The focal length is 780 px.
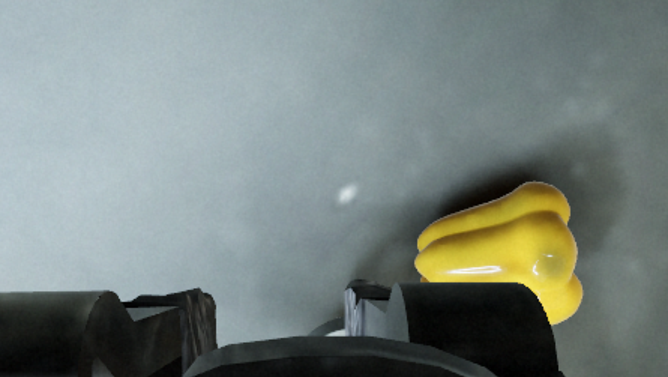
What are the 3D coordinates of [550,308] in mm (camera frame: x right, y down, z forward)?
(73, 41, 268)

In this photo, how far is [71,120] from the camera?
11.28 inches

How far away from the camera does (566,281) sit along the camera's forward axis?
0.871 ft

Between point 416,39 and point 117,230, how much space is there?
0.14 meters

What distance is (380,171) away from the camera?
11.72 inches

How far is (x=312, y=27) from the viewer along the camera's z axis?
272mm

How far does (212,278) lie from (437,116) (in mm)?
113

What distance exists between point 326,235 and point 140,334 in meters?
0.19

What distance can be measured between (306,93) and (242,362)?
0.22 m

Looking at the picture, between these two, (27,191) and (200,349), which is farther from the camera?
(27,191)

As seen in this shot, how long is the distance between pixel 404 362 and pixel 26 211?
26.9cm

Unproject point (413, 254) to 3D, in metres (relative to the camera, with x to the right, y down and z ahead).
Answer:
(0.032, 0.026, 0.315)

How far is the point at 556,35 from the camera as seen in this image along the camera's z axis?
274 millimetres

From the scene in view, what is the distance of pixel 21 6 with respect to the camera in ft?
0.88

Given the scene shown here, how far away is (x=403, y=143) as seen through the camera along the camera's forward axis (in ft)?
0.96

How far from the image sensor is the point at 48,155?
29.3 cm

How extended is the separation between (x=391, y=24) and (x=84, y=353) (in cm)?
19.5

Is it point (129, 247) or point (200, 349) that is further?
point (129, 247)

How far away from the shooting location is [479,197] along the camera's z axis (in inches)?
11.93

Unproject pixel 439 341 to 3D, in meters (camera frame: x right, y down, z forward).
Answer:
(0.013, 0.020, 0.101)
